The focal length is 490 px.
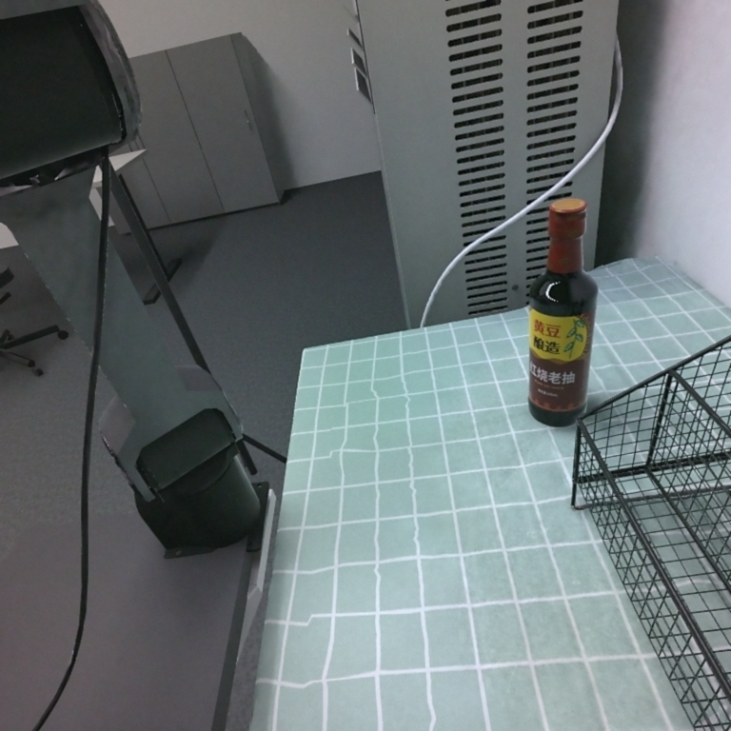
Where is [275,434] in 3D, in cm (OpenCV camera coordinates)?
(-32.7, 25.1, 176.5)

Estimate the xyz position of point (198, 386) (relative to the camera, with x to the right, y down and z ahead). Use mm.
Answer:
(-131, 17, 380)

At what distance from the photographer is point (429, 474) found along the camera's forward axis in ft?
1.74

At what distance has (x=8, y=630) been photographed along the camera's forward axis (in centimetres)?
43.1

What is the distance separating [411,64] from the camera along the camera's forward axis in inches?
26.01

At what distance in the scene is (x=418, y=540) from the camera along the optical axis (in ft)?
1.53

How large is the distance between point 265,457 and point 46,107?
157.5 centimetres

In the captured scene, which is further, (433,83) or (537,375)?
(433,83)

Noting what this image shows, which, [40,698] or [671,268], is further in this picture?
[671,268]

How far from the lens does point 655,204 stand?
31.31 inches

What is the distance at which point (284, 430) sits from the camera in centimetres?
177.3

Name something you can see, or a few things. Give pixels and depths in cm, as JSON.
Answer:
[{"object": "black wire container", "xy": [617, 473], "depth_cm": 43.7}, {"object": "dark soy sauce bottle", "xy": [569, 311], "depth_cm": 45.4}]

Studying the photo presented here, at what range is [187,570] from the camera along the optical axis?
0.45 meters

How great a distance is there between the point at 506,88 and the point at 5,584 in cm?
84.0

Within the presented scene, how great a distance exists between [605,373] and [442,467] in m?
0.25

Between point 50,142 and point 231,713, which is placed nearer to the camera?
point 50,142

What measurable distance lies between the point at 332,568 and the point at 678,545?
0.30m

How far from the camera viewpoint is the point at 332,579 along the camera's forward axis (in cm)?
45.2
